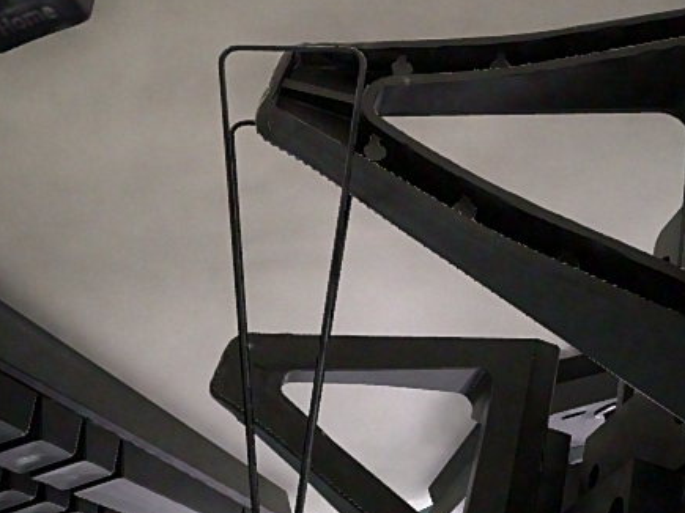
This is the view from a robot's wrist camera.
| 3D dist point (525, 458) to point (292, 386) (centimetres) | 11.9 |
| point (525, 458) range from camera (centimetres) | 21.8 |
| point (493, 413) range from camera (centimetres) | 22.1 |
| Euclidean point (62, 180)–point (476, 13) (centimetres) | 7.9 |
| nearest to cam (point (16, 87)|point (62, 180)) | point (16, 87) |
